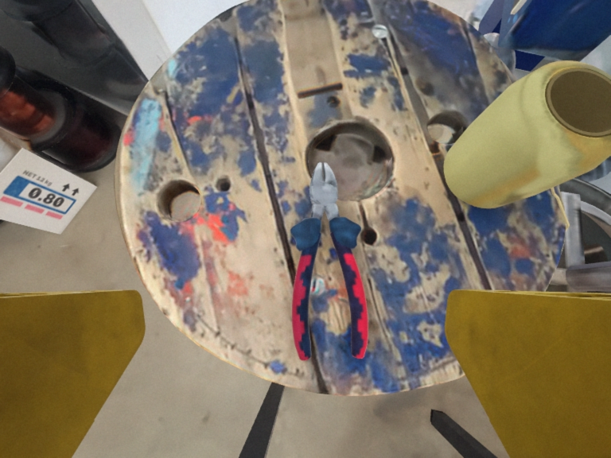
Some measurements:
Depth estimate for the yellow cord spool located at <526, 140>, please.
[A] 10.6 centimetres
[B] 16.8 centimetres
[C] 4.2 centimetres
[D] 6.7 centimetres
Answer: B
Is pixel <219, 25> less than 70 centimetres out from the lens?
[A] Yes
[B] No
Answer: A
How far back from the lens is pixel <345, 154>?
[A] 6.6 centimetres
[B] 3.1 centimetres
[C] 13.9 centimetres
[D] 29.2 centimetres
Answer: D
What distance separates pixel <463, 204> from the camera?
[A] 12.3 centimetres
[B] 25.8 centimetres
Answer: B
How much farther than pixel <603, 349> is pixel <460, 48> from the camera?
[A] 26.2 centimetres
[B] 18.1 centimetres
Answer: A
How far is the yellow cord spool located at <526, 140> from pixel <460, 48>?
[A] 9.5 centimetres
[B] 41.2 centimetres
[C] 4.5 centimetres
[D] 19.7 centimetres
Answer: D
